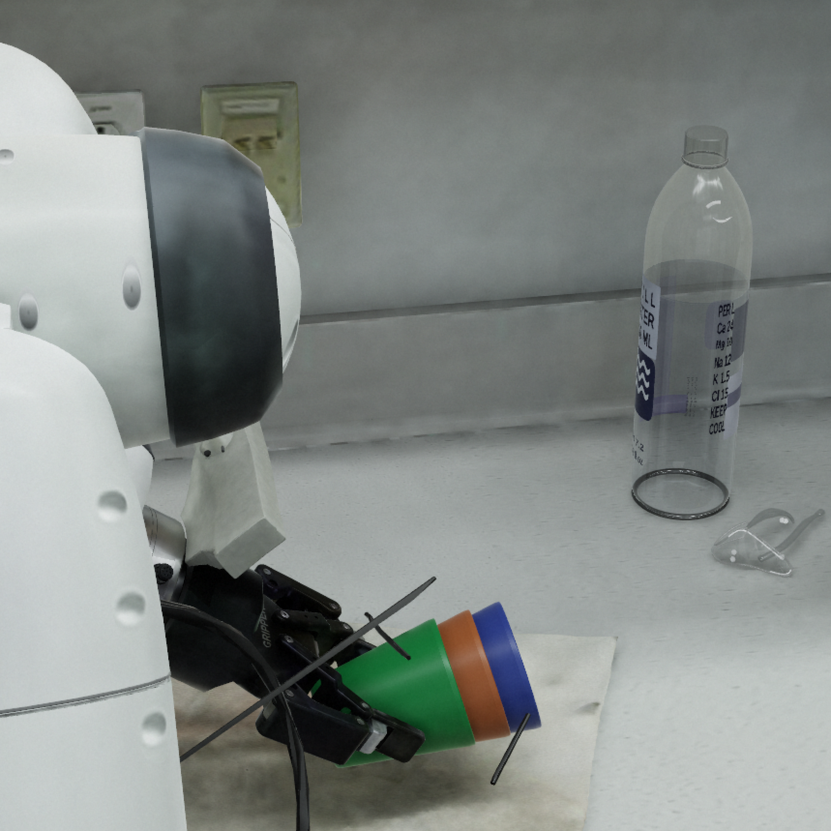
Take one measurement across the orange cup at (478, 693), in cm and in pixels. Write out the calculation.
Real size ≈ 7.5 cm
Edges: (453, 616), (494, 738)
Apparent size = sqrt((494 - 453)^2 + (738 - 616)^2) = 129 px
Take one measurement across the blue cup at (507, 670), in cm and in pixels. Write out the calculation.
Real size ≈ 7.6 cm
Edges: (486, 606), (527, 730)
Apparent size = sqrt((527 - 486)^2 + (730 - 606)^2) = 131 px
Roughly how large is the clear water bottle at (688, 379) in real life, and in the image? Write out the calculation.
Real size ≈ 27.1 cm
Edges: (678, 520), (704, 165)
Apparent size = sqrt((704 - 678)^2 + (520 - 165)^2) = 356 px
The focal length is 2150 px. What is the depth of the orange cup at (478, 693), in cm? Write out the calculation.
Depth = focal length * real size / apparent size = 2150 * 7.5 / 129 = 125.0 cm
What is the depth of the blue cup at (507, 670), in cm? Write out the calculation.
Depth = focal length * real size / apparent size = 2150 * 7.6 / 131 = 124.7 cm
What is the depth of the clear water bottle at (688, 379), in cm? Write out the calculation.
Depth = focal length * real size / apparent size = 2150 * 27.1 / 356 = 163.7 cm
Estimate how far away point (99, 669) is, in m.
0.588
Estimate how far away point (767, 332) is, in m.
1.758
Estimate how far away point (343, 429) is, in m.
1.709
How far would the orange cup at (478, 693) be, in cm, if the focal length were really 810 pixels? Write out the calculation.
Depth = focal length * real size / apparent size = 810 * 7.5 / 129 = 47.1 cm
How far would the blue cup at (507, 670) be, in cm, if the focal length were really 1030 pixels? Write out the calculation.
Depth = focal length * real size / apparent size = 1030 * 7.6 / 131 = 59.8 cm
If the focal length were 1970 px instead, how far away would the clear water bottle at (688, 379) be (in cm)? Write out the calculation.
Depth = focal length * real size / apparent size = 1970 * 27.1 / 356 = 150.0 cm
